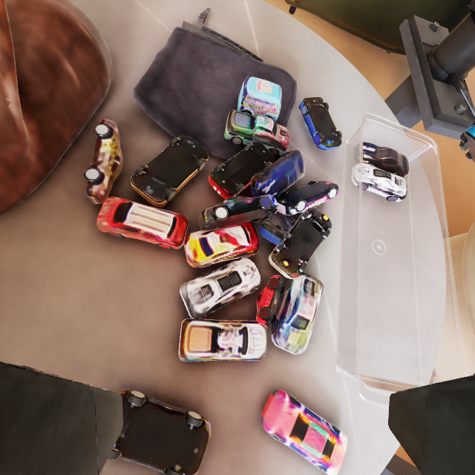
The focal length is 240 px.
- gripper translation to the red toy wagon at 143,217: left 0.08 m, up 0.06 m and forward 0.11 m
- end effector centering move for the overturned toy car at 231,170: left 0.01 m and up 0.10 m
- fingertips to the point at 146,260: 0.14 m
